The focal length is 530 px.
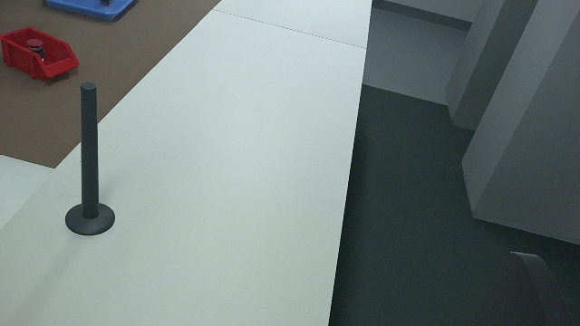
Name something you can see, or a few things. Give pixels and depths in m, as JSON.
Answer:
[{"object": "red bin", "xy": [55, 61], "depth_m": 1.487}]

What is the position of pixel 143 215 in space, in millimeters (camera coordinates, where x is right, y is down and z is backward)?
(-298, 108, -1084)

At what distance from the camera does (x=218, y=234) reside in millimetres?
1084

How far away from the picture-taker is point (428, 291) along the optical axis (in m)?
2.14

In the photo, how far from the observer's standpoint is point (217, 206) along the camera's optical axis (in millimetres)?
1153

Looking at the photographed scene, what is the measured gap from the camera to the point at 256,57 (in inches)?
70.69

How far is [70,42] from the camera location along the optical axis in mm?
1621

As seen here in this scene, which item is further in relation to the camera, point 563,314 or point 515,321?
point 515,321

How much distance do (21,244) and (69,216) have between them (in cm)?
9.8

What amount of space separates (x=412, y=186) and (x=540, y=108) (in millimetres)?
732

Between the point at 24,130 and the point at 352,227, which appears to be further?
the point at 352,227

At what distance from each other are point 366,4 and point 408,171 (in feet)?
2.92

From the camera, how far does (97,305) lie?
89.4 centimetres

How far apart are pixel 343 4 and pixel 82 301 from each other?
1.98m

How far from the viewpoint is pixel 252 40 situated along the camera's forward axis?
1.91m

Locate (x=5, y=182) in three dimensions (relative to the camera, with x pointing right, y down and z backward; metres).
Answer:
(-0.580, 0.040, -1.088)

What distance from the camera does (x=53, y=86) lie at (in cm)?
140.2

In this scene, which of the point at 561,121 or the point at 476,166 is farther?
the point at 476,166
